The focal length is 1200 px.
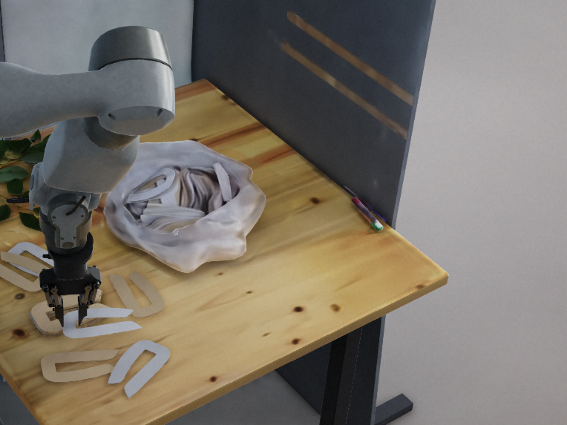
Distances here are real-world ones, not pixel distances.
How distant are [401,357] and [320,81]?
96.2 cm

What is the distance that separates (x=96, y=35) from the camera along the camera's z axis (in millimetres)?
2465

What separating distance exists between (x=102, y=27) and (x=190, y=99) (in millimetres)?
246

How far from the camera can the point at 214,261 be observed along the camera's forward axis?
214.8 centimetres

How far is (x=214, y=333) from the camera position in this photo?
78.79 inches

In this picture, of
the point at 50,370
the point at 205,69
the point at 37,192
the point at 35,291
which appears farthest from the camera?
the point at 205,69

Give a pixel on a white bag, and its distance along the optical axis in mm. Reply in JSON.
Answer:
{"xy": [233, 220], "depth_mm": 2119}

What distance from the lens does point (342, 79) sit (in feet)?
7.40

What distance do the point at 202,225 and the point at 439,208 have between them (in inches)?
61.26

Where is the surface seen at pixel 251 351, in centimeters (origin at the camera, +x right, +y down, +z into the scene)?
(-5.3, 22.8, 197.5)

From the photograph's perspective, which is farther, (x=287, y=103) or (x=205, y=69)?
(x=205, y=69)

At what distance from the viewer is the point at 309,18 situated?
89.64 inches

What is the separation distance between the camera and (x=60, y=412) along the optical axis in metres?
1.83

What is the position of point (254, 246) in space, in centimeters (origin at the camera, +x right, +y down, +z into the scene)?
(-5.4, 6.2, 219.1)

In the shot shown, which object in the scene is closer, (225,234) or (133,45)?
(133,45)

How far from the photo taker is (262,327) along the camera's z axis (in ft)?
6.63

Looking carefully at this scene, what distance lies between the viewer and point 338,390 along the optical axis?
2354mm

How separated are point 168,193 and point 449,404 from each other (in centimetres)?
107.2
